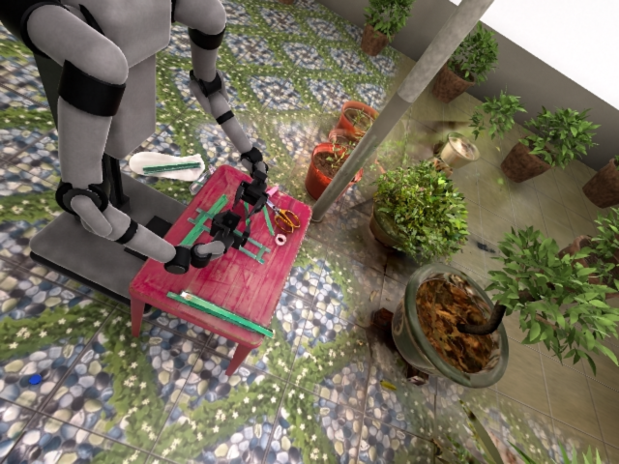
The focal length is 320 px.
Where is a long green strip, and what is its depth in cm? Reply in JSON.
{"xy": [238, 318], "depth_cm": 96.5}
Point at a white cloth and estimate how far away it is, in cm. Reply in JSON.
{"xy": [149, 157], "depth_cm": 170.3}
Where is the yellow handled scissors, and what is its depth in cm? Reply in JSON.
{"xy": [274, 207], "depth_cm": 124.7}
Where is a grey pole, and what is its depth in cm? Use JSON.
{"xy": [385, 122], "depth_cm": 137.8}
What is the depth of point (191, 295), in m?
0.951
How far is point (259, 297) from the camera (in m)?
1.041
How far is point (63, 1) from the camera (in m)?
0.558
